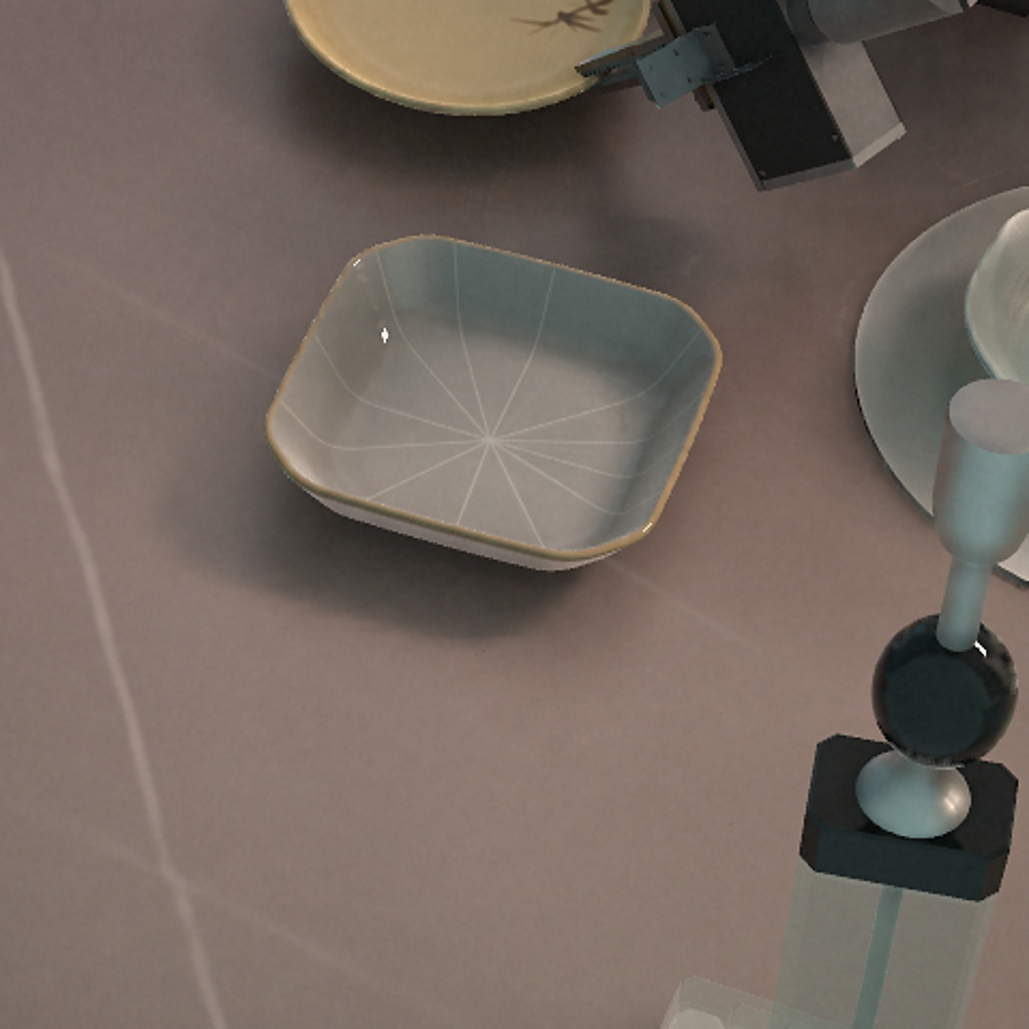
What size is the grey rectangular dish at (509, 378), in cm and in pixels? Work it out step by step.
Physical size ≈ 20.0 cm
Edges: (300, 347), (685, 457)
Apparent size = √((685 - 300)² + (457 - 347)²) = 400 px
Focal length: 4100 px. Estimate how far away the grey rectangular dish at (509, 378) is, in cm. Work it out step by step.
Distance from the camera = focal length × physical size / apparent size = 4100 × 20.0 / 400 = 205.0 cm
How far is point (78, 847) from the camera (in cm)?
186.0
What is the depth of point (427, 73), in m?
2.226
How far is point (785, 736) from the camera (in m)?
1.926
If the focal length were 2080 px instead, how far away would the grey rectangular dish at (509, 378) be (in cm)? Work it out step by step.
Distance from the camera = focal length × physical size / apparent size = 2080 × 20.0 / 400 = 104.0 cm
